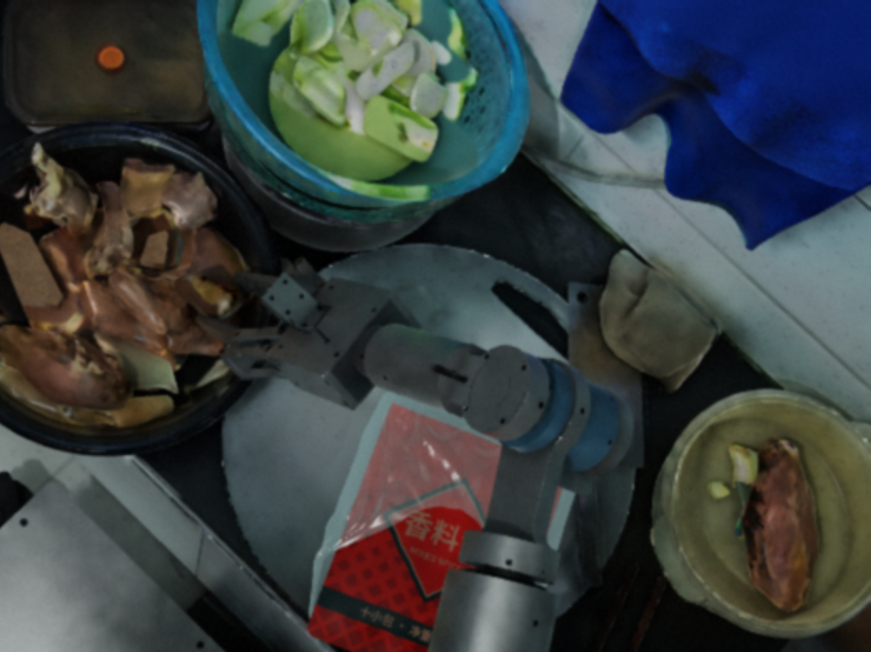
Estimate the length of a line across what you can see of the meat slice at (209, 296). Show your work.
Actual size ≈ 6.0 cm
Edges: (175, 281), (238, 309)
Size in pixels = √((238 - 175)² + (309 - 281)²) = 69 px
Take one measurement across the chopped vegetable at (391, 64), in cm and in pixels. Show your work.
Actual size ≈ 6.6 cm
Edges: (357, 95), (413, 46)
Size in pixels = √((413 - 357)² + (95 - 46)²) = 74 px
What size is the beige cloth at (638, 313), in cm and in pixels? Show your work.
Actual size ≈ 10.8 cm
Edges: (605, 289), (700, 358)
Size in pixels = √((700 - 605)² + (358 - 289)²) = 117 px
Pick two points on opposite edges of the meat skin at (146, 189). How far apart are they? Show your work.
Actual size ≈ 4.1 cm
Edges: (118, 186), (163, 192)
Size in pixels = √((163 - 118)² + (192 - 186)²) = 45 px
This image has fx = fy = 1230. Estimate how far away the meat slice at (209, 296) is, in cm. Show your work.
Distance = focal length · actual size / size in pixels = 1230 · 6.0 / 69 = 107.0 cm
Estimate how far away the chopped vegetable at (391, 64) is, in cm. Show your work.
Distance = focal length · actual size / size in pixels = 1230 · 6.6 / 74 = 109.7 cm
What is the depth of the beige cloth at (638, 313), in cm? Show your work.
Distance = focal length · actual size / size in pixels = 1230 · 10.8 / 117 = 113.5 cm
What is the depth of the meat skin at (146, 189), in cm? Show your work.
Distance = focal length · actual size / size in pixels = 1230 · 4.1 / 45 = 112.1 cm
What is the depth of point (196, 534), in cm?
126.7
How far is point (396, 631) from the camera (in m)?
1.03
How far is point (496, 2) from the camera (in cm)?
104.4
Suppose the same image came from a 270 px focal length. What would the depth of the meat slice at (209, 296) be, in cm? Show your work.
Distance = focal length · actual size / size in pixels = 270 · 6.0 / 69 = 23.5 cm
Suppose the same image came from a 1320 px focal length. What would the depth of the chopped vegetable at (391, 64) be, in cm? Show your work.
Distance = focal length · actual size / size in pixels = 1320 · 6.6 / 74 = 117.7 cm
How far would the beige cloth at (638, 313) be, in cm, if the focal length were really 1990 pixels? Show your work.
Distance = focal length · actual size / size in pixels = 1990 · 10.8 / 117 = 183.7 cm
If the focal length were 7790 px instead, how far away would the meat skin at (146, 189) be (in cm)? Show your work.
Distance = focal length · actual size / size in pixels = 7790 · 4.1 / 45 = 709.8 cm
